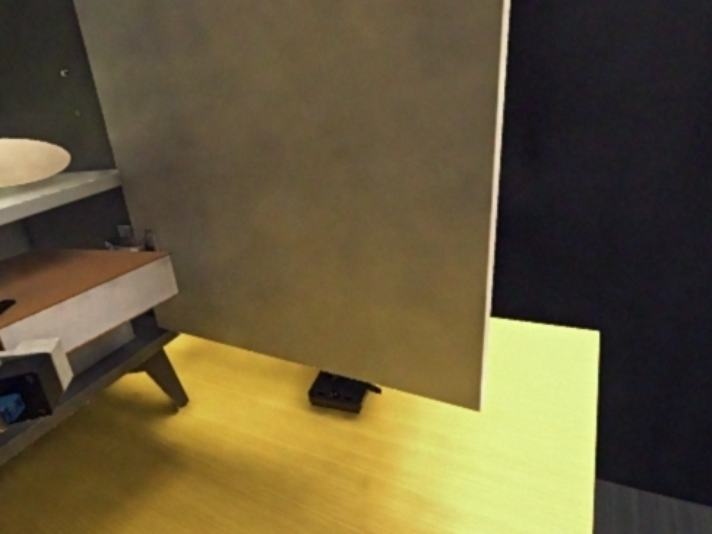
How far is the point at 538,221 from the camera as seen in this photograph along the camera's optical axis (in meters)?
1.24

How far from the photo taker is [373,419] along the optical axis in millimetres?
577

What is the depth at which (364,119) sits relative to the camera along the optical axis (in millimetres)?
333

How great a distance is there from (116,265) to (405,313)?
0.25 m

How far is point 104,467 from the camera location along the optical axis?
0.48 m

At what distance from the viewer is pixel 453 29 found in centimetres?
29.6

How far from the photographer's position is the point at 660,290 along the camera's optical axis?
1250 mm

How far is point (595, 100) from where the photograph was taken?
1125mm

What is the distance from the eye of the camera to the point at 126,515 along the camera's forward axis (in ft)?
1.38

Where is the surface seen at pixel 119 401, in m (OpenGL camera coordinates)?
(-0.360, -0.204, -0.594)

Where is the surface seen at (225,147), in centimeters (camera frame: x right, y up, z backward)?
(-12.2, 10.2, -38.4)

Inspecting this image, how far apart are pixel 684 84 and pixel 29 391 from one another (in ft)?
4.02

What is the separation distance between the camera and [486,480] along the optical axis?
498mm

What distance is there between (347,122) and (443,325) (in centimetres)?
16.4

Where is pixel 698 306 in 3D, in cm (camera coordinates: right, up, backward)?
(67.6, -9.9, -124.5)
